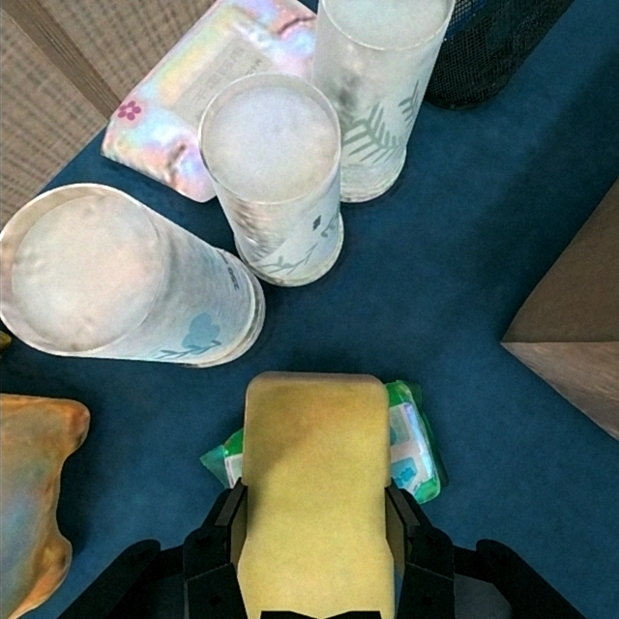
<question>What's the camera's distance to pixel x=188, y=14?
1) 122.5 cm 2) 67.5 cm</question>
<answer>2</answer>
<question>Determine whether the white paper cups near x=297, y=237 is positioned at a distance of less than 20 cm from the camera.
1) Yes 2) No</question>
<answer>1</answer>
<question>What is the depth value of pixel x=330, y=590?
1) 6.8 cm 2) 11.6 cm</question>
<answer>2</answer>
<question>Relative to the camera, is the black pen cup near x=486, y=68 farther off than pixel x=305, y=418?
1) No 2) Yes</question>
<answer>2</answer>
